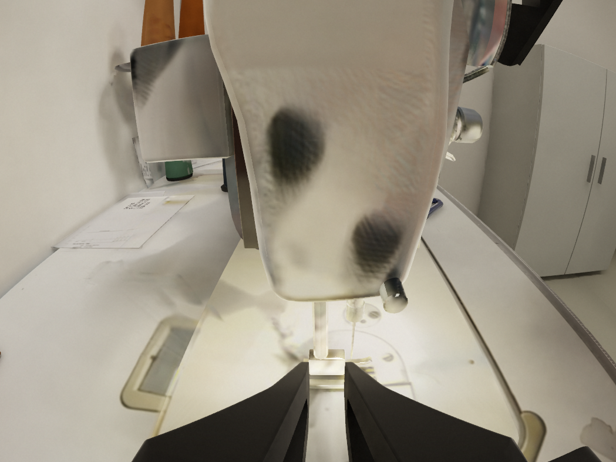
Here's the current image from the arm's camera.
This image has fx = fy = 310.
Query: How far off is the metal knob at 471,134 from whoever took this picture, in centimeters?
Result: About 11.9 cm
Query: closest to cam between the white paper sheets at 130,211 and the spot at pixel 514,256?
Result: The spot at pixel 514,256
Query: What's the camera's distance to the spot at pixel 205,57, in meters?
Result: About 0.073 m
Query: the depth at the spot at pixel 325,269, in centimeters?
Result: About 8.7 cm
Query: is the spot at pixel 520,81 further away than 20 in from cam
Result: Yes
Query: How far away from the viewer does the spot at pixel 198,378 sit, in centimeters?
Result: About 14.2 cm
